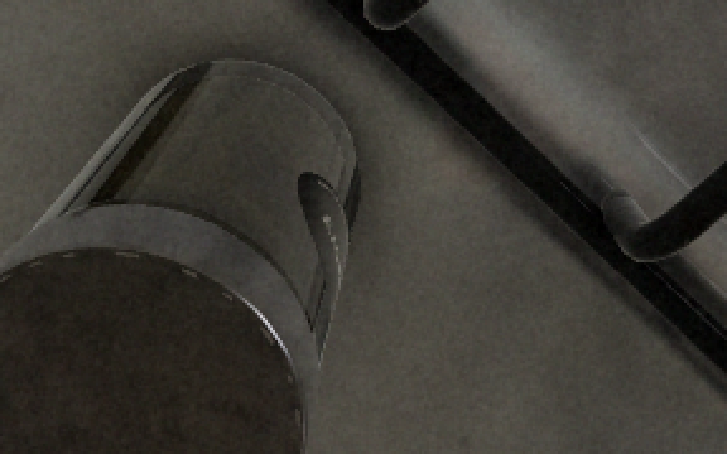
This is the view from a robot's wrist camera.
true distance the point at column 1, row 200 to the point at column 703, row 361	13 centimeters.
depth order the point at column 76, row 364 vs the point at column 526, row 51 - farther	The point at column 526, row 51.
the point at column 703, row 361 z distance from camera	26 centimeters.
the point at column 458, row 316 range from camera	26 centimeters.
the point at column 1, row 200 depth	26 centimeters.
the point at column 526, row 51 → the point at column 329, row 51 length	4 centimeters.
